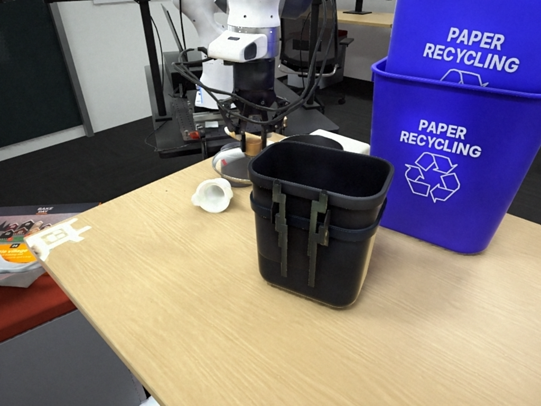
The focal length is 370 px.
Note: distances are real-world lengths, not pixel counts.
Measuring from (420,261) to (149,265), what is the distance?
0.49 meters

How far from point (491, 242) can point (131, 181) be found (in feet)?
7.17

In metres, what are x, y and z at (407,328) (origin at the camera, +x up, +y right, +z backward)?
(-0.185, 0.202, -0.547)

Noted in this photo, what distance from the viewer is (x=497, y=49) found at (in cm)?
50.0

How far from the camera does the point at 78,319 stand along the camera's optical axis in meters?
0.89

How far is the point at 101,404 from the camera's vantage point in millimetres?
1060

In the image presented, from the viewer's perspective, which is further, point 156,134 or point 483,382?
point 156,134

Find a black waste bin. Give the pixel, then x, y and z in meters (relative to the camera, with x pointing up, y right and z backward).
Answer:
[346, 251], at (-0.066, 0.102, -0.495)

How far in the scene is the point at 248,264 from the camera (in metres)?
0.67

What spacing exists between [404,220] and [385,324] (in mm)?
232

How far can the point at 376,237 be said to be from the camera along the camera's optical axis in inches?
28.60

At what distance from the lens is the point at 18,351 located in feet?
2.72

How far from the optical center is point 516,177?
573 mm

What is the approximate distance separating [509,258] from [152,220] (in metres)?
0.70

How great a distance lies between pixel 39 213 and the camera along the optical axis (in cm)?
104.6

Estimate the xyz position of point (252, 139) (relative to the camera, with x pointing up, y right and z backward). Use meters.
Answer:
(0.125, -0.036, -0.729)

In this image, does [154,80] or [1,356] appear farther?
[154,80]
